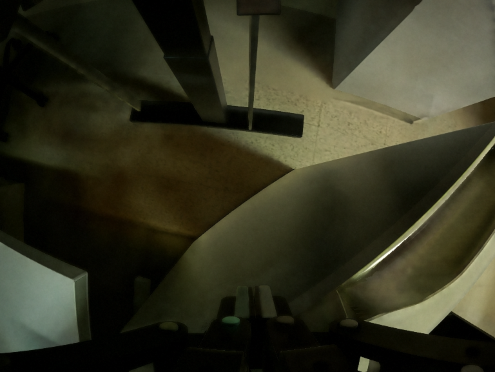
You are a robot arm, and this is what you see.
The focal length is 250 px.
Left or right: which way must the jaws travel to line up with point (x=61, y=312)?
left
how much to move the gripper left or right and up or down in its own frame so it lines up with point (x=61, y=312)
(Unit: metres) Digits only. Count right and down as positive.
-0.218, 0.081
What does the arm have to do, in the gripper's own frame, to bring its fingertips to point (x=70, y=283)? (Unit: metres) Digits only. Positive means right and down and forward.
-0.191, 0.038, 0.099
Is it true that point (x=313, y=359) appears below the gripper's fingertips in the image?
Yes
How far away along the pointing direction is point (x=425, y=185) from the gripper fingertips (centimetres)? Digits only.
1.2
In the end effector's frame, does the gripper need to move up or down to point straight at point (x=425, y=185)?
up
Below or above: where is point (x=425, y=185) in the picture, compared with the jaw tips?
Above
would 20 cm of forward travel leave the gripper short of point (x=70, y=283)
No
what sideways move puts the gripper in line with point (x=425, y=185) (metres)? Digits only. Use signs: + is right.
0.106
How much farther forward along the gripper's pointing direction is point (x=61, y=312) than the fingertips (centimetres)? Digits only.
10.3
